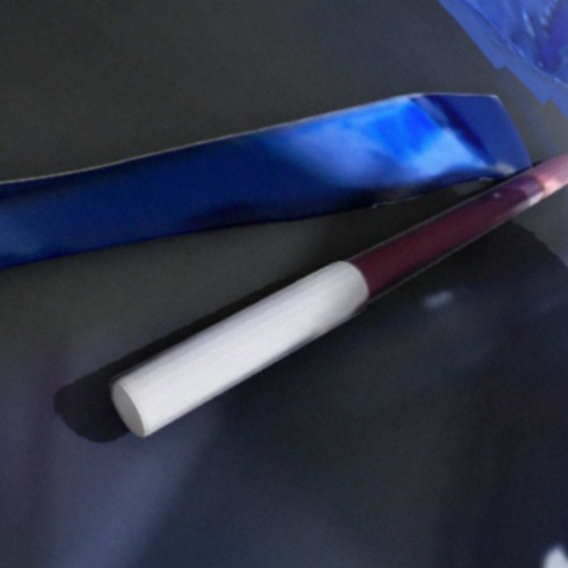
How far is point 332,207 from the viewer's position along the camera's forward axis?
123mm

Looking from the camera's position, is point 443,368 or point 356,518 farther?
point 443,368

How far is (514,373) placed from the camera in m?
0.129

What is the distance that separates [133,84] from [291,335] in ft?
0.204

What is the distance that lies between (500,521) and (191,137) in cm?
10.6

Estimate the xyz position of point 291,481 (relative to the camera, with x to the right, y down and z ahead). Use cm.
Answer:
(0.2, 3.6, 9.4)

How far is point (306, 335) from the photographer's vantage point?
96 mm

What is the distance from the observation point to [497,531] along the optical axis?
0.354 ft

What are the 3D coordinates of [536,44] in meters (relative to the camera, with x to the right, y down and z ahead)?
(0.083, -0.079, 0.166)

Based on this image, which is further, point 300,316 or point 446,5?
point 446,5

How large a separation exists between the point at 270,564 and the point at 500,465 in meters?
0.060

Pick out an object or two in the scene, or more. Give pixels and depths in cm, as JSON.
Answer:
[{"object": "glossy blue strip", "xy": [24, 217], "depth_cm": 9.1}, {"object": "dark red pen", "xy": [419, 242], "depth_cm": 11.6}]

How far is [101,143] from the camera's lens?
0.106 metres

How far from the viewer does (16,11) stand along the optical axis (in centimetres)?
11.0

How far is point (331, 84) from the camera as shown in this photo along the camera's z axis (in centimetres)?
14.2

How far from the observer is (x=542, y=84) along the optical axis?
0.136m

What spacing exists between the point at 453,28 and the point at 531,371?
125mm
